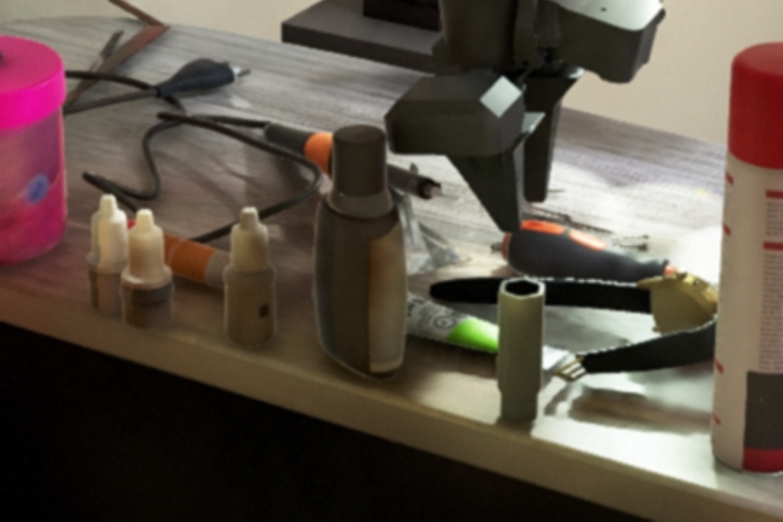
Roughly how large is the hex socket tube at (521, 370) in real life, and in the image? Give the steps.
Physical size ≈ 7.1 cm
Opposite edges: (521, 278), (521, 423)
Size in the image = 423 - 278 = 145 px
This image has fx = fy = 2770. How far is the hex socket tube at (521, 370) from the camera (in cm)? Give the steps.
Distance from the camera = focal length · physical size / size in the image = 2770 · 7.1 / 145 = 135.6 cm
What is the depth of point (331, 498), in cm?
143.3
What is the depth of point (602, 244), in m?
1.478
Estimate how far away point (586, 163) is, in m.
1.635
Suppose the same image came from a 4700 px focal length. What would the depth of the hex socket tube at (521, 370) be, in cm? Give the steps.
Distance from the camera = focal length · physical size / size in the image = 4700 · 7.1 / 145 = 230.1 cm
